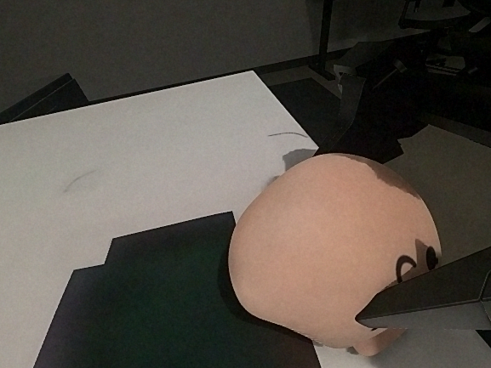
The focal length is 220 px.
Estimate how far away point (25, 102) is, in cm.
87.4
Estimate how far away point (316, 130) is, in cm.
163.3
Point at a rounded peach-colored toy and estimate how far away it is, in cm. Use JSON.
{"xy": [316, 269], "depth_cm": 7.2}
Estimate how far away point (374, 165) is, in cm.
9.0
